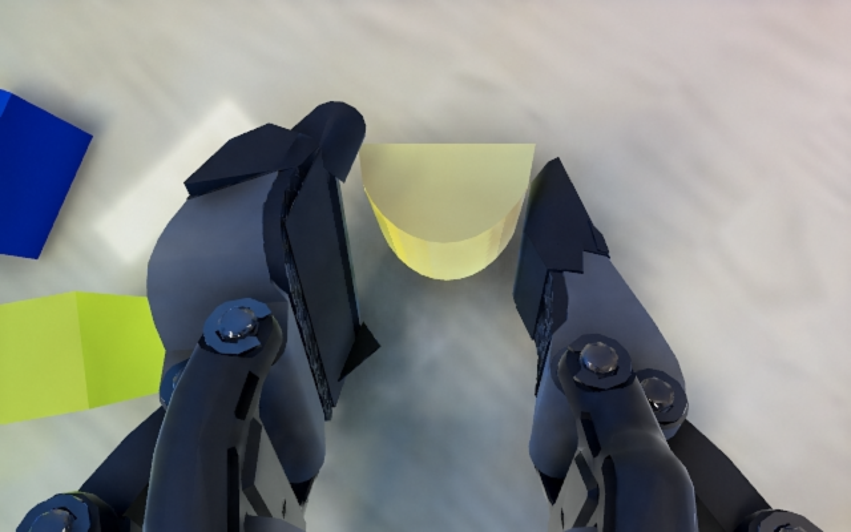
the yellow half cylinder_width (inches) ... 1.1
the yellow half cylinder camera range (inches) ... 4.5
